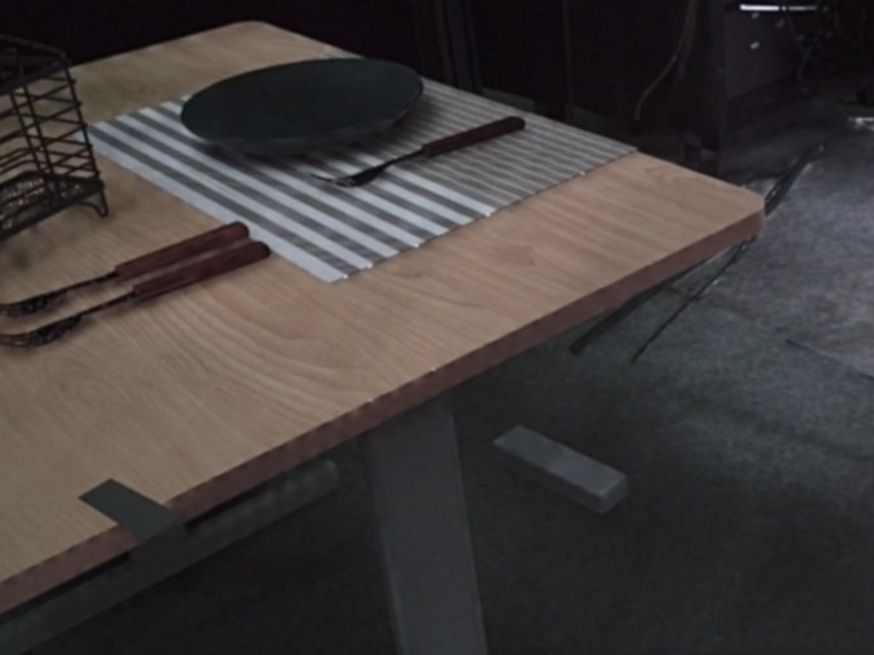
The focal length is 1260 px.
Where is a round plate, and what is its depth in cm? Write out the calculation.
Location: (303, 94)
Edges: (183, 124), (422, 90)
Span in the image = √((422 − 183)² + (124 − 90)²) = 241 px
Physical span ≈ 20.7 cm
Distance = focal length × physical span ÷ span in the image = 1260 × 20.7 ÷ 241 = 108.2 cm
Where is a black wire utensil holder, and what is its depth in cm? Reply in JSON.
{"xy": [66, 178], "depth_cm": 98.7}
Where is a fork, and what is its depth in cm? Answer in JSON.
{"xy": [495, 128], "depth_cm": 107.0}
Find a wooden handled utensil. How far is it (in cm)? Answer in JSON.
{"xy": [41, 303], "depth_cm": 85.6}
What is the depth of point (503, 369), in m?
1.902
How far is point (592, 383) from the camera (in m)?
1.849
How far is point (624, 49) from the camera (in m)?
2.411
